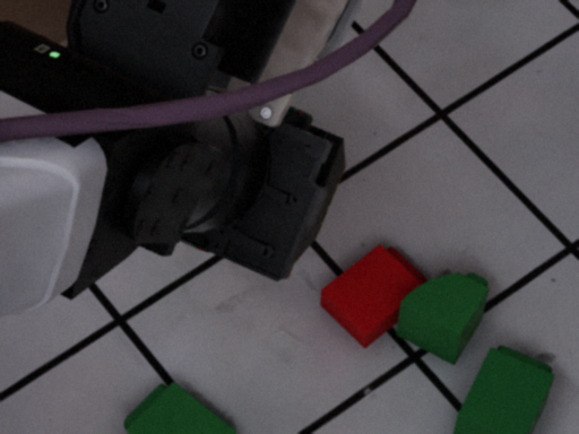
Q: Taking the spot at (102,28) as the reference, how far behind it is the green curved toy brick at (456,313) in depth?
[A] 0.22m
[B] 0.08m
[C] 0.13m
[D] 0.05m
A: [A]
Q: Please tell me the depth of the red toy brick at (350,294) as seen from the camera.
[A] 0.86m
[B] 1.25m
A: [A]
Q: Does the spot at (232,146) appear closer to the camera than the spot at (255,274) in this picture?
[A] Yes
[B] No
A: [A]
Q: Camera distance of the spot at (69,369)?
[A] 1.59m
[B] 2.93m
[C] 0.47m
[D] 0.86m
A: [D]
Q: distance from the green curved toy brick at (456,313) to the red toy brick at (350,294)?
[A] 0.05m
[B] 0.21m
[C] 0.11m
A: [A]
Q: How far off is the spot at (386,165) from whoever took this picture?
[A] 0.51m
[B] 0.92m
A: [B]
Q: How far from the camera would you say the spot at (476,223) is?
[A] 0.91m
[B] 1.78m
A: [A]
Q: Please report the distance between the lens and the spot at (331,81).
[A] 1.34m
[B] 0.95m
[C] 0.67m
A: [B]
